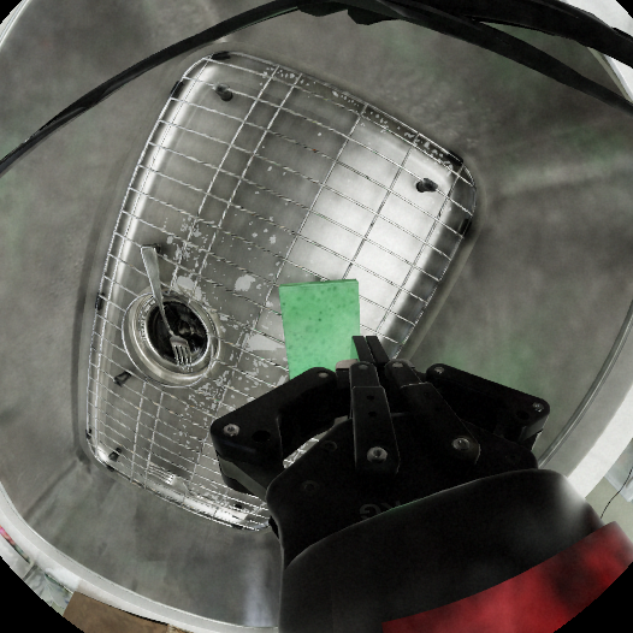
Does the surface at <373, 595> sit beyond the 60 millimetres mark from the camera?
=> no
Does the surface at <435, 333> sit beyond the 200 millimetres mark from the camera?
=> yes
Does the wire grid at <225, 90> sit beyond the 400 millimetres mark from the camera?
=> no
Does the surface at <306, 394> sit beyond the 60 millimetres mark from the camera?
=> yes
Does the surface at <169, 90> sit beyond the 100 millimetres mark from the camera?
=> yes
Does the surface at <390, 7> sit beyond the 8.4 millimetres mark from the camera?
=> yes
